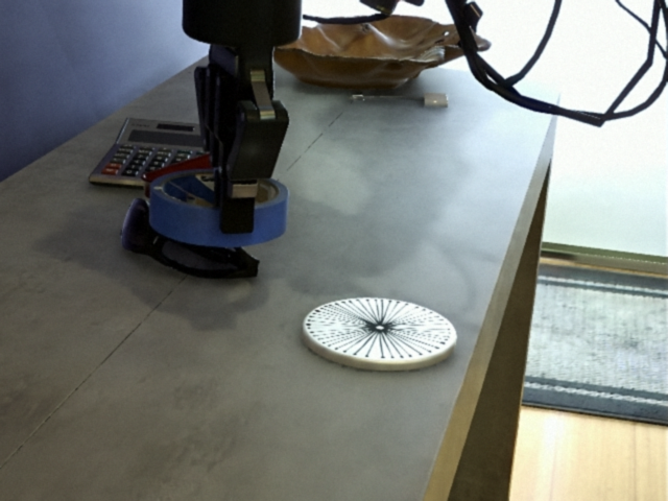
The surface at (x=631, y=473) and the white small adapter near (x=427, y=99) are 1.03 m apart.
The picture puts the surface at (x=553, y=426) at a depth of 2.38 m.
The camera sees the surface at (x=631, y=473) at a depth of 2.24 m.
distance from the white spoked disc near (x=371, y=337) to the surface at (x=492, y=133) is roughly 0.57 m
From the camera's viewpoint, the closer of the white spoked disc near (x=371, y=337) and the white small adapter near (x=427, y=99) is the white spoked disc.
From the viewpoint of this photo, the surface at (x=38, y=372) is 0.81 m away.
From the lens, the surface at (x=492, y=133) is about 1.39 m away.
